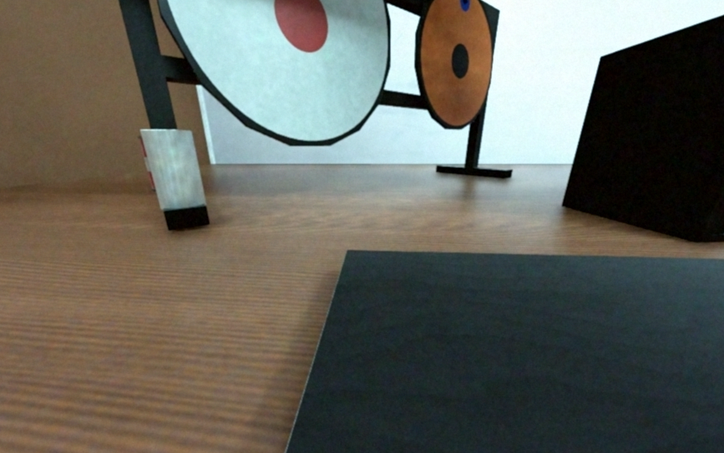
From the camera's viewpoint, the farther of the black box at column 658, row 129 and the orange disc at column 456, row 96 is the orange disc.
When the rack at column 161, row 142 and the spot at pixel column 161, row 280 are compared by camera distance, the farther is the rack at column 161, row 142.
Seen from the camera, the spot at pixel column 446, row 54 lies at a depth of 28.1cm.
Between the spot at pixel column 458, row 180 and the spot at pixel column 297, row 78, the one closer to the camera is the spot at pixel column 297, row 78.
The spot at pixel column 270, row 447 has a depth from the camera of 3.9cm.
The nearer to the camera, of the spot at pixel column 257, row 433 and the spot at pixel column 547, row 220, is the spot at pixel column 257, row 433.
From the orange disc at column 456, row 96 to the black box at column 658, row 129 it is 19.8cm.
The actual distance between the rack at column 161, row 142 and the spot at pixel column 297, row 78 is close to 10.5cm.
